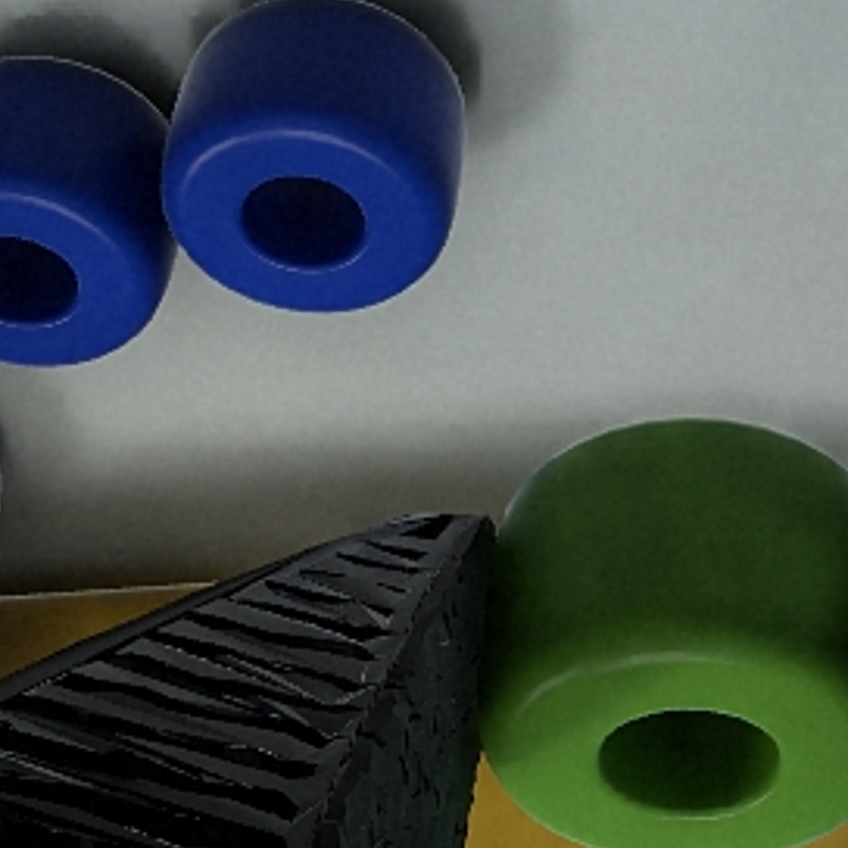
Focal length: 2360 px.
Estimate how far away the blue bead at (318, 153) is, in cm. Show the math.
True size ~ 2.7 cm
Edges: (171, 124), (460, 182)
Size in pixels = sqrt((460 - 171)**2 + (182 - 124)**2) = 295 px
Distance from the camera = focal length * true size / size in pixels = 2360 * 2.7 / 295 = 21.6 cm
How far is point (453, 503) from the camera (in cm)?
28.2
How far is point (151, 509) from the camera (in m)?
0.28
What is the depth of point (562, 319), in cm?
26.0
